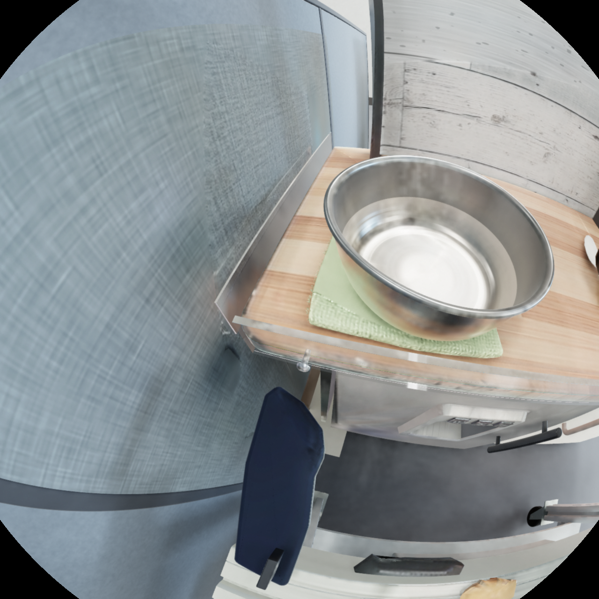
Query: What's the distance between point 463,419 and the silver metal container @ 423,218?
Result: 195 mm
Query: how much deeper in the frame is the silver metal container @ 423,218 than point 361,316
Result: 31 mm
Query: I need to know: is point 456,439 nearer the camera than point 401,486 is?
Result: Yes
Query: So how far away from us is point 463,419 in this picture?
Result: 199 mm
